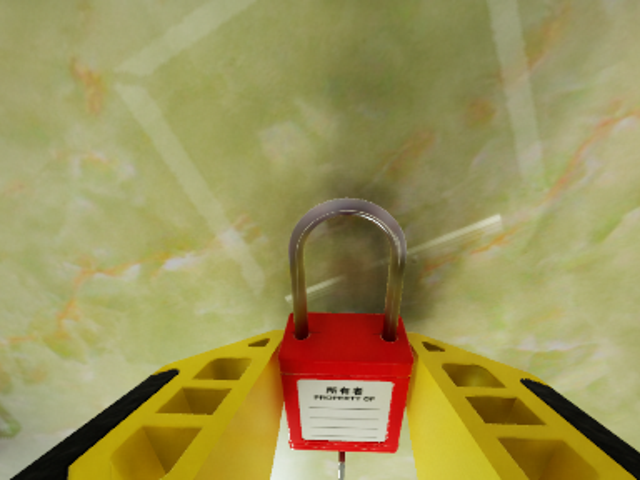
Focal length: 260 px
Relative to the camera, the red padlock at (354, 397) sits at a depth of 0.08 metres.
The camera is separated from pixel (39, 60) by 0.08 metres.
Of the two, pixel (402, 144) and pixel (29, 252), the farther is pixel (29, 252).
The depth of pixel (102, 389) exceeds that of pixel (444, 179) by 0.06 metres.
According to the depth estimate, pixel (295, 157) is 0.08 metres from the camera.
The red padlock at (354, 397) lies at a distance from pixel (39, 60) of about 0.13 metres.
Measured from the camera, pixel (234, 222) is 0.09 metres away.
